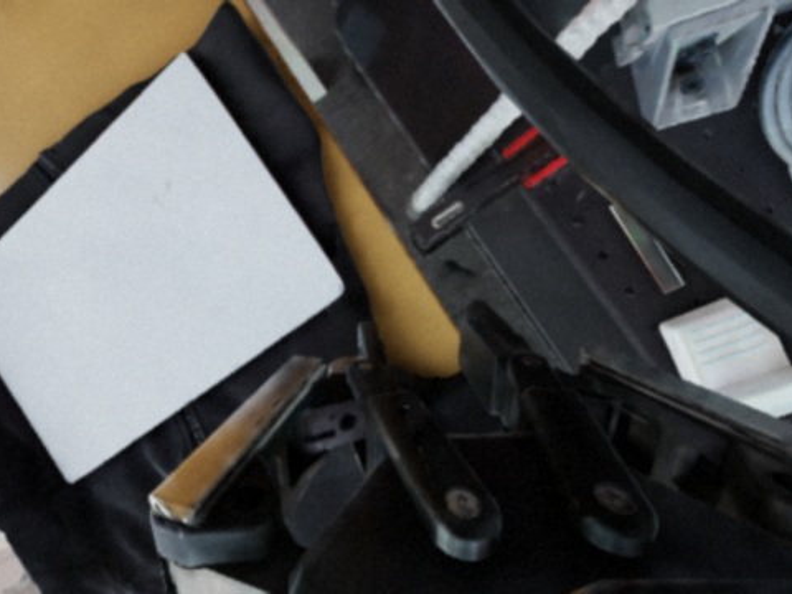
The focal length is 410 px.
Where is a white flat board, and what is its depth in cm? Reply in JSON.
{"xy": [192, 302], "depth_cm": 30.0}
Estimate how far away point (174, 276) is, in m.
0.301
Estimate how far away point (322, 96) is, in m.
1.012
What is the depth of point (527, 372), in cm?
11.6
